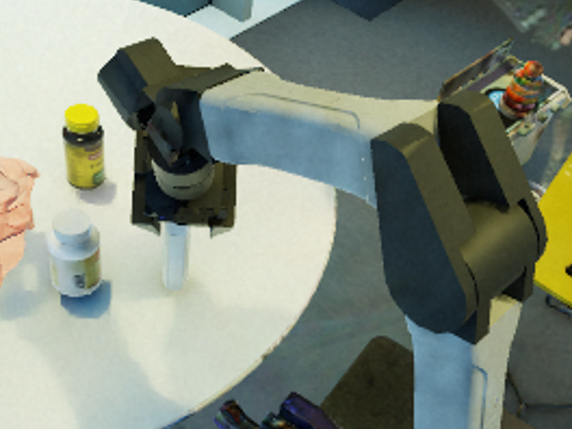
Between pixel (120, 150) and the white bottle located at (178, 265), which is nearer the lens?
The white bottle located at (178, 265)
Tell me the distance between the white bottle located at (178, 265) and pixel (120, 150). Round it.
~26 centimetres
Find the depth of pixel (141, 423). Round it.
~77 centimetres
Camera distance of pixel (187, 341)? Round it.
~85 centimetres
How far does pixel (137, 170) sit from pixel (187, 341)? Round it.
~21 centimetres
Is the camera more than 300 centimetres away from pixel (293, 367)?
No
Estimate, in the real 3D scene, the distance from pixel (293, 367) to pixel (141, 423). Round it.
~137 centimetres
